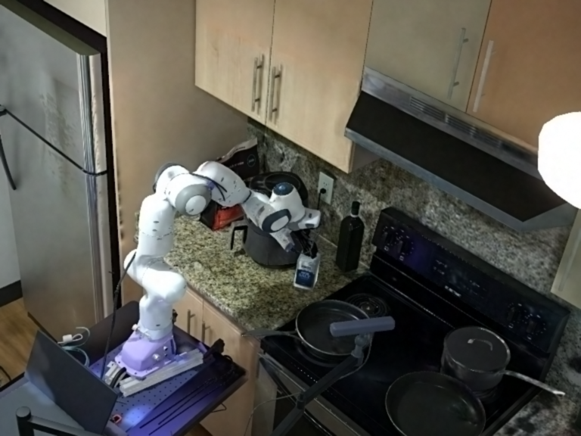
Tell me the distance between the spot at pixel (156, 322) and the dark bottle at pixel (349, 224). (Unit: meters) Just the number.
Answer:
0.84
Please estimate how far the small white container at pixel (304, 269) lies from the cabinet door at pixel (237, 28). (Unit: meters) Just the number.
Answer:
0.91
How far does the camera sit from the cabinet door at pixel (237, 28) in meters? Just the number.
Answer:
2.87
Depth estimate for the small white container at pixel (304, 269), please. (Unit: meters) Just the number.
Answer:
3.04
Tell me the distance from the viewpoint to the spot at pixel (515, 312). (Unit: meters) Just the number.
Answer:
2.68
